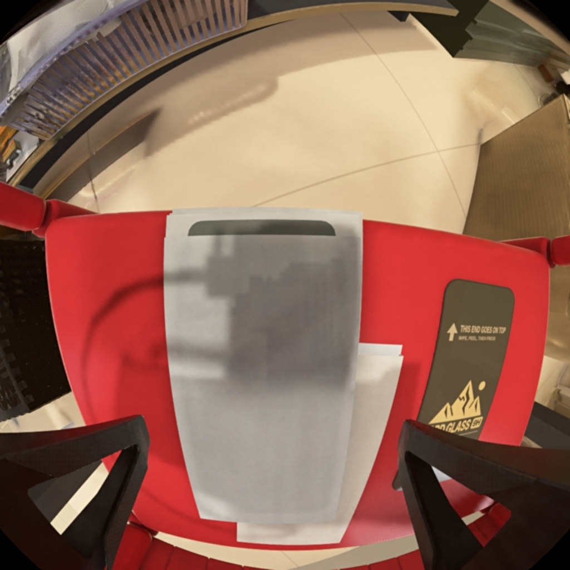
**the spot at column 508, row 309 further from lens than the lilac plastic basket at column 101, row 75**
nope

**How much farther from the camera is the spot at column 547, row 410 than the spot at column 474, row 449? Answer in cm.**
Something like 17.7 cm.

**Given the spot at column 375, row 496 and the spot at column 9, row 199, return the one closer to the camera.**
I'd say the spot at column 9, row 199.

